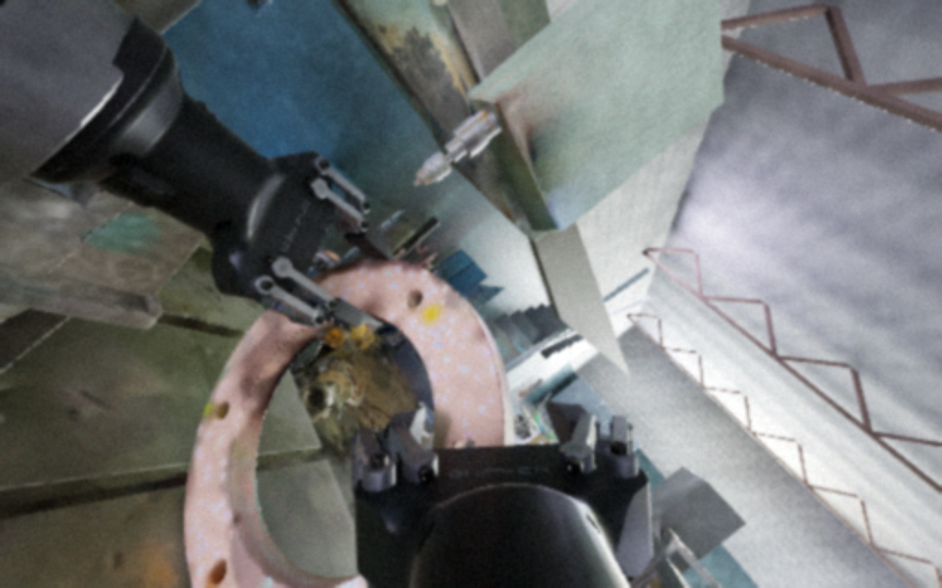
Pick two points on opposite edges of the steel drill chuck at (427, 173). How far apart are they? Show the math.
Actual size ≈ 11.9 cm
Edge pixels: (414, 184), (451, 156)
Apparent size = √((451 - 414)² + (184 - 156)²) = 46 px
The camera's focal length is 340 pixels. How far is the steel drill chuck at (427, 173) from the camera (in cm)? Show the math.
Depth = focal length × actual size / apparent size = 340 × 11.9 / 46 = 88.0 cm
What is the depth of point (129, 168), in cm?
12.6
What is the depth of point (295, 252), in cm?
19.4
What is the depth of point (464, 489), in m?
0.103
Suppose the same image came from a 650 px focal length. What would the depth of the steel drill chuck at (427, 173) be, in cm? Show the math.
Depth = focal length × actual size / apparent size = 650 × 11.9 / 46 = 168.2 cm
